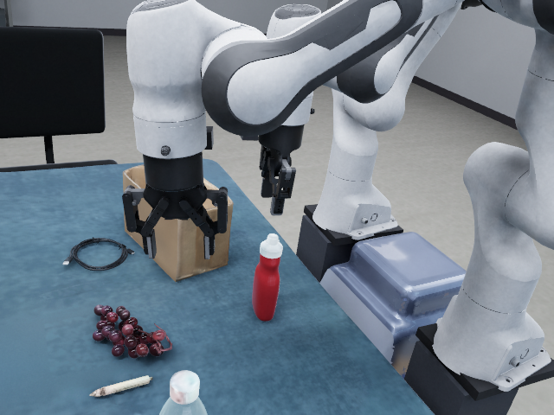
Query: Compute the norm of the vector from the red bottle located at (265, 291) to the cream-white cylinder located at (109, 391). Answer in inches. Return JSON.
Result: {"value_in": 12.4}
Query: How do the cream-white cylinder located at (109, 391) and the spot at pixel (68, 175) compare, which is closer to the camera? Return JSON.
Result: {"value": "cream-white cylinder located at (109, 391)"}
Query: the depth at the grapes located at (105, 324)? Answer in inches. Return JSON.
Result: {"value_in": 37.0}
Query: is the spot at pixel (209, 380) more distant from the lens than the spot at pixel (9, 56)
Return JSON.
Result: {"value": false}
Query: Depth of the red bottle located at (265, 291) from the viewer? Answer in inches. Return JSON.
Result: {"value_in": 39.1}
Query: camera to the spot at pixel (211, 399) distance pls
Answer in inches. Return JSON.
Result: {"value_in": 33.5}
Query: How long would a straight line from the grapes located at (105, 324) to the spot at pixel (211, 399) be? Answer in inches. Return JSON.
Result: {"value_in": 9.3}
